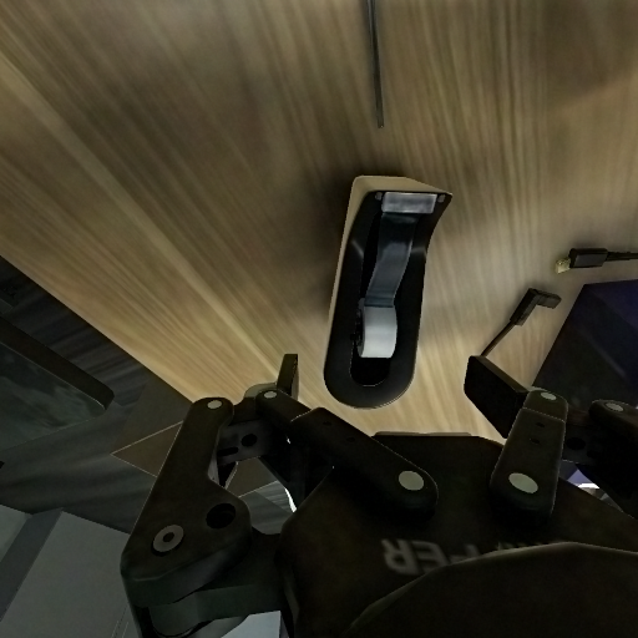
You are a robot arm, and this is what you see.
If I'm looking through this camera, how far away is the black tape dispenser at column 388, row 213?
Depth: 5.7 inches.
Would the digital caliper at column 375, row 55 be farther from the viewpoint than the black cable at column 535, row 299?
no
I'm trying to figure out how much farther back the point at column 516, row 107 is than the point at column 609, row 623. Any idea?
5.5 inches more distance.
